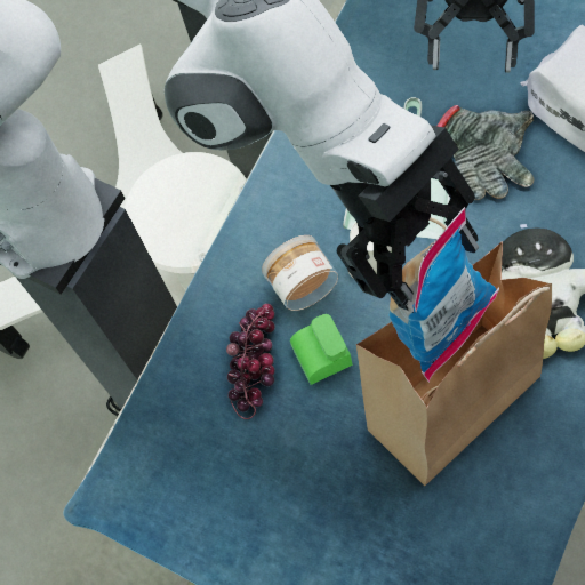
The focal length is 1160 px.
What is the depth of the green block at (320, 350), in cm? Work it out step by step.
Real span ≈ 7.1 cm
Edge pixels: (308, 325), (332, 374)
Span in the image = √((332 − 308)² + (374 − 325)²) = 55 px
Depth = focal length × real span / span in the image = 1160 × 7.1 / 55 = 149.7 cm
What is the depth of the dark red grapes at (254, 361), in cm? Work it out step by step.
Real span ≈ 5.7 cm
Edge pixels: (230, 361), (273, 361)
Span in the image = 273 − 230 = 43 px
Depth = focal length × real span / span in the image = 1160 × 5.7 / 43 = 153.8 cm
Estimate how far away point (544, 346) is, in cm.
146.1
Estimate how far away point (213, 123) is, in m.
0.998
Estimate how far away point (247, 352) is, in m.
1.510
